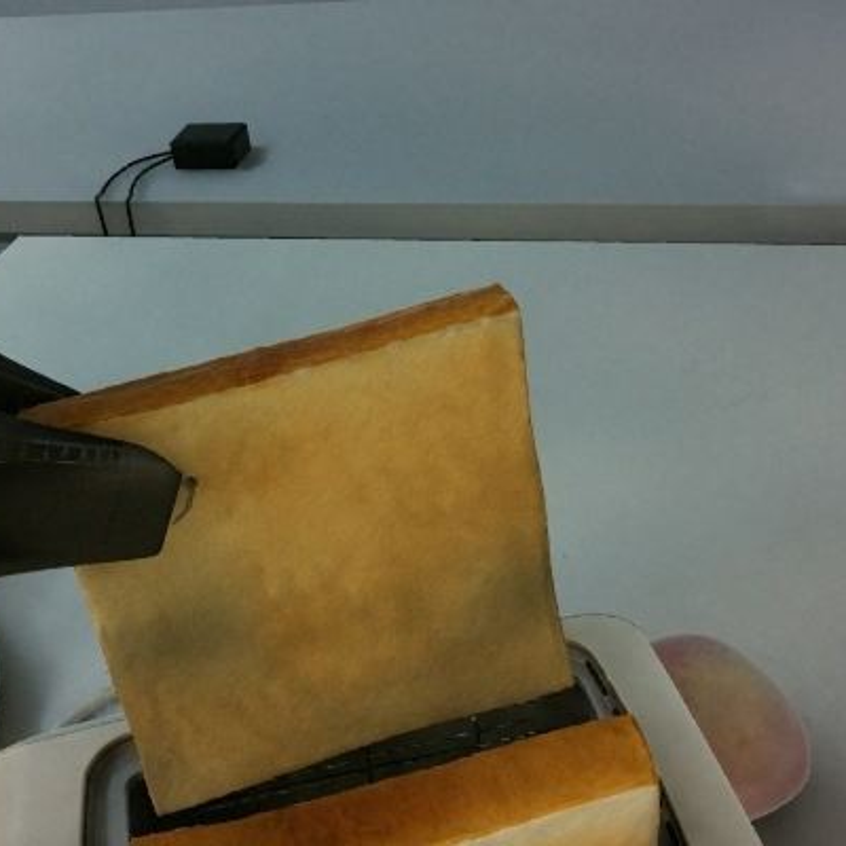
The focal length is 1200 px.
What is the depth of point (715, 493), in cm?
65.4
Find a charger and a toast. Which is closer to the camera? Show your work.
Charger: pixel (214, 144), depth ≈ 104.3 cm
Toast: pixel (394, 485), depth ≈ 27.6 cm
Depths: 27.6 < 104.3
Answer: toast
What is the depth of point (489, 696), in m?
0.313
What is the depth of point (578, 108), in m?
1.074
